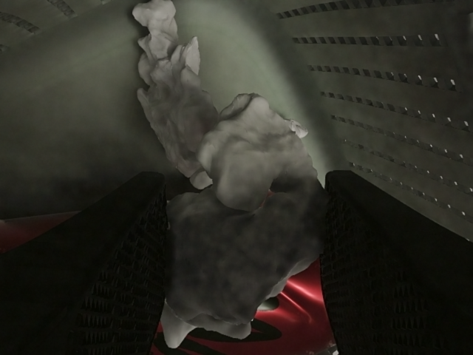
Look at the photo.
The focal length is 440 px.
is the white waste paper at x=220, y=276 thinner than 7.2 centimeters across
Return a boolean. true
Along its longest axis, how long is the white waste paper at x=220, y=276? 0.049 meters
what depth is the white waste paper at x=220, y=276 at 0.075 meters
